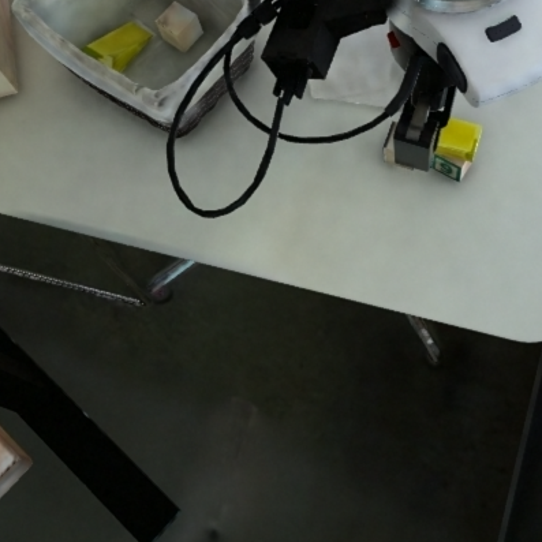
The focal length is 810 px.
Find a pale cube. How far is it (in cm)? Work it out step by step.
Pixel: (180, 30)
Edge pixels: (165, 12), (195, 42)
Size in pixels = √((195 − 165)² + (42 − 12)²) = 42 px
Actual size ≈ 3.8 cm
Distance = focal length × actual size / size in pixels = 810 × 3.8 / 42 = 73.3 cm
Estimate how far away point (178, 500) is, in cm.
134.9
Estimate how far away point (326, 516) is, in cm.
132.3
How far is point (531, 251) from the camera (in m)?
0.695
